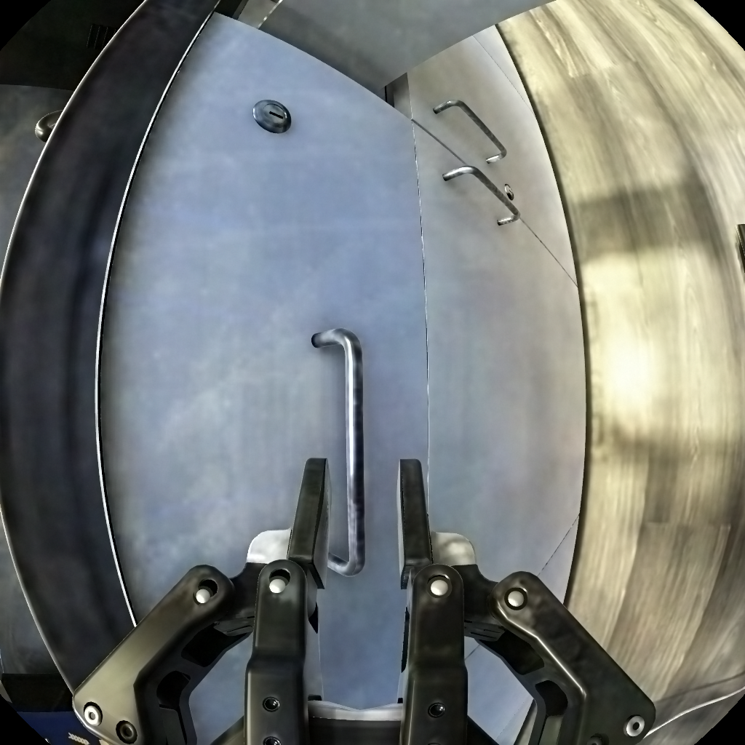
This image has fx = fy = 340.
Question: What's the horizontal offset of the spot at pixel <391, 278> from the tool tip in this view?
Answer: right 1.4 cm

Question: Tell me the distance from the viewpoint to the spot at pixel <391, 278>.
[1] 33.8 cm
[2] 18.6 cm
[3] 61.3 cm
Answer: 2

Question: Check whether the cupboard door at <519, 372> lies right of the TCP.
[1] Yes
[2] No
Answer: 1

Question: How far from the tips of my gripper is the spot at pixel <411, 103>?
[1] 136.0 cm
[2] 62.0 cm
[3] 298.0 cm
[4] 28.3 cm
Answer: 4

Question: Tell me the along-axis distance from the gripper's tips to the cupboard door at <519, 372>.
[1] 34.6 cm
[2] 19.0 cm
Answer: 2

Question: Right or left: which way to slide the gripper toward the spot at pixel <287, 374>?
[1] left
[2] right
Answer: 1

